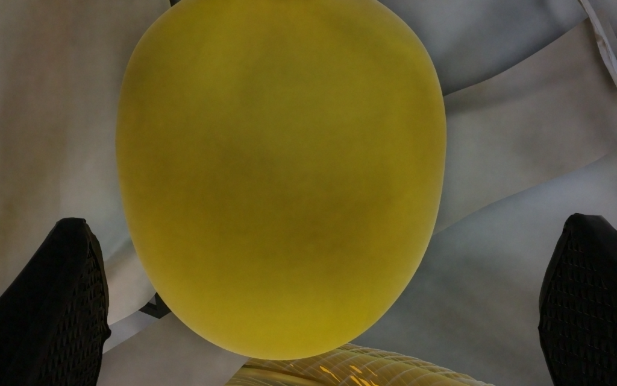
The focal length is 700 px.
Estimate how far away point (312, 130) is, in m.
0.106
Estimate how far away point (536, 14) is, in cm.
13.2
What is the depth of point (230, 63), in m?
0.106
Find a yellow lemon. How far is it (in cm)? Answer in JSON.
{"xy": [281, 231], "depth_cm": 11.0}
